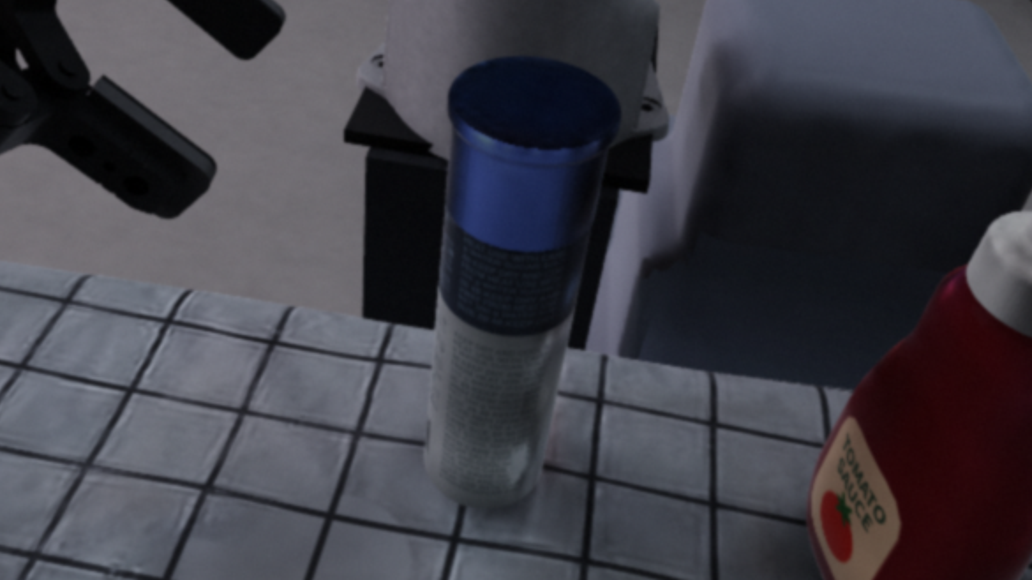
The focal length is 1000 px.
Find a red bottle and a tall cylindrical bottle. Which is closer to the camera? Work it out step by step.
Red bottle: pixel (971, 408), depth: about 27.8 cm
Tall cylindrical bottle: pixel (496, 390), depth: about 33.1 cm
Comparison: 27.8 < 33.1
Answer: red bottle
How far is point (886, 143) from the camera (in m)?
0.612
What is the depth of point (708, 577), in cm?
35.8
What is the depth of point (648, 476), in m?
0.390
